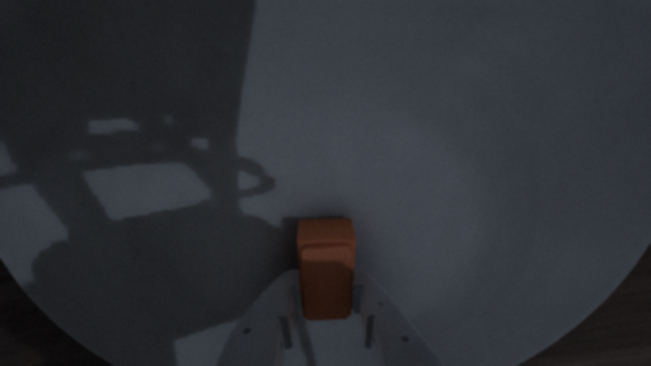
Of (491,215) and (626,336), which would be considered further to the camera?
(626,336)

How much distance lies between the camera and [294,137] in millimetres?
66

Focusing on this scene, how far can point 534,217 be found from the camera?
0.075m

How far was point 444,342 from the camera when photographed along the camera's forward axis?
0.104 metres

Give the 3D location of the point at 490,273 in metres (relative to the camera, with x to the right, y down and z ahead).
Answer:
(0.058, 0.032, 0.090)

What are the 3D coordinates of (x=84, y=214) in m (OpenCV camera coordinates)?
(-0.062, 0.008, 0.066)

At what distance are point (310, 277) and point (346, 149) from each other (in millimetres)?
37

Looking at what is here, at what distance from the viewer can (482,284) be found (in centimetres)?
9.2

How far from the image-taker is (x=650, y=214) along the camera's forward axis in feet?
0.212

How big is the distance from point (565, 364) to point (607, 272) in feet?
0.350

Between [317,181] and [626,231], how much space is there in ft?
0.279

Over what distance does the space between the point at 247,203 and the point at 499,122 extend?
0.070 meters

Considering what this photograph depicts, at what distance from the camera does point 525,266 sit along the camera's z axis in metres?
0.084

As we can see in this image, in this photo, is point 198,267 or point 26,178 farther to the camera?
point 198,267

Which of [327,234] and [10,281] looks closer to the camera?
[327,234]

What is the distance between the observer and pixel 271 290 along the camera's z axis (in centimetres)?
7.0

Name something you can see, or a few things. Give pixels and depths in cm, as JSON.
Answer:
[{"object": "orange block", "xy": [327, 252], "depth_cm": 6.7}]

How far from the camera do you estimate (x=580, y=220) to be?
0.234 ft
